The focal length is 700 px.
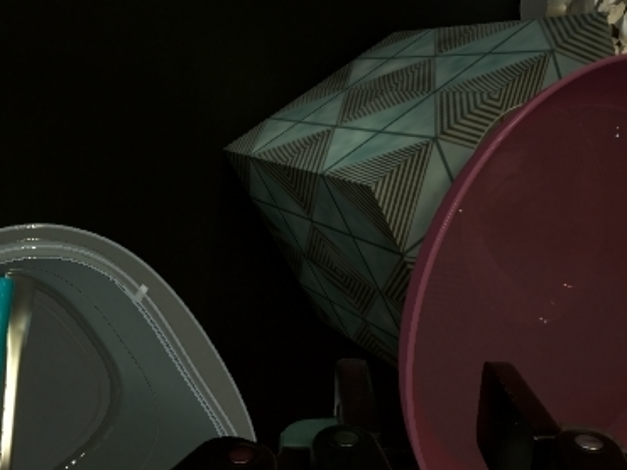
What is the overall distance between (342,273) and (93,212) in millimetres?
112

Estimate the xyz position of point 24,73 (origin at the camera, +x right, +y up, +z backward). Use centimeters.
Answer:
(-11.6, 6.5, -28.3)

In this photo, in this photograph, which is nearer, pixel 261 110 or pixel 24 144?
pixel 24 144

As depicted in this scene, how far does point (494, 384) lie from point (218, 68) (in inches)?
8.43

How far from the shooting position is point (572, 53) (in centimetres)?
24.5

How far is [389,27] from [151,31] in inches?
4.84

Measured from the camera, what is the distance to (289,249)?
338mm

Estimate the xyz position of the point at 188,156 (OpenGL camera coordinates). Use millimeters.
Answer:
(-57, 36, -322)

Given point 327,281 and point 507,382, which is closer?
point 507,382

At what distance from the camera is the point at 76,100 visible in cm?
29.4

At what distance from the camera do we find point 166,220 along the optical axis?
0.323 metres

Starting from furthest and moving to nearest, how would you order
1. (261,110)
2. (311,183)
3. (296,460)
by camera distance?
1. (261,110)
2. (311,183)
3. (296,460)

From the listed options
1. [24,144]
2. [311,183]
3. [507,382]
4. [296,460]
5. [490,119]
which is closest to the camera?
[296,460]

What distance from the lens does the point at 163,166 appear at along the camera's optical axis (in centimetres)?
31.7

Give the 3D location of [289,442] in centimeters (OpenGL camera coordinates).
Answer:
(-0.4, -3.9, -13.1)

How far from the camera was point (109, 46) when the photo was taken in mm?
296

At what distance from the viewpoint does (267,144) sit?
302mm

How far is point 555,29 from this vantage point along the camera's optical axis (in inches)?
10.05

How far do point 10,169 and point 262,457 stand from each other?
0.711 feet

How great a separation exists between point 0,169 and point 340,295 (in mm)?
152

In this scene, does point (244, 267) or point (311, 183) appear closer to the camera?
point (311, 183)

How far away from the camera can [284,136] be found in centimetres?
30.1

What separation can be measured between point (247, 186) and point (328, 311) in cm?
7.4
